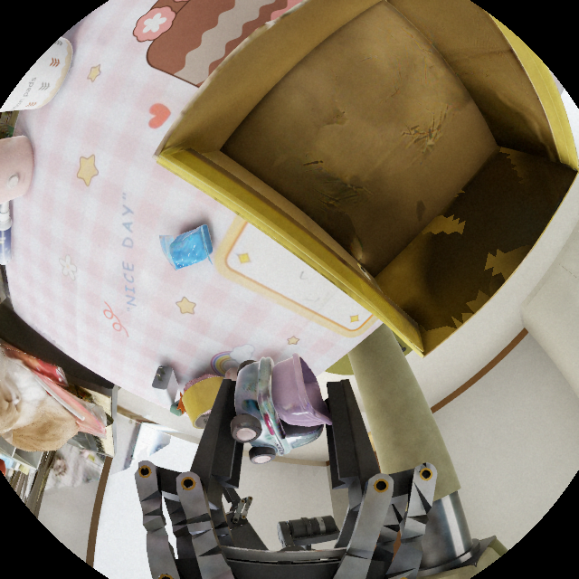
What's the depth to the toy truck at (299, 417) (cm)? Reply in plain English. Seen from the camera, the toy truck at (299, 417) lies at a depth of 9.0cm.
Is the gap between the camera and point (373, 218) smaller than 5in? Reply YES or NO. NO
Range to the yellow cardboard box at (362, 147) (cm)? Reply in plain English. The range from the camera to the yellow cardboard box at (362, 147) is 17.5cm.
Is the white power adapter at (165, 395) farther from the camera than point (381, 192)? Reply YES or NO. YES
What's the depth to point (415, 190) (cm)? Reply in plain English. The distance from the camera to point (415, 190) is 19.7cm.
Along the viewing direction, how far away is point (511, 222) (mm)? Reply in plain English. The depth of point (511, 222) is 131mm.
